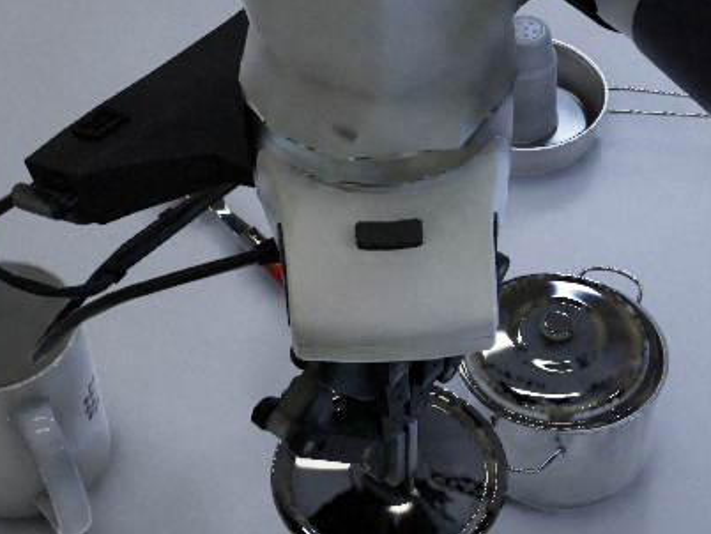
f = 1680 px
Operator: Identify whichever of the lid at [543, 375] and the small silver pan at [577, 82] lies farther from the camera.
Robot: the small silver pan
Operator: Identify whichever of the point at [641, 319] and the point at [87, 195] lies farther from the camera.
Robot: the point at [641, 319]
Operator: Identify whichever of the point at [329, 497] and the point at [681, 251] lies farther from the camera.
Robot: the point at [681, 251]
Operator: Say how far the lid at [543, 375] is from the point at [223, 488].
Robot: 17.2 centimetres
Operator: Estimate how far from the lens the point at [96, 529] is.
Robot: 80.6 centimetres
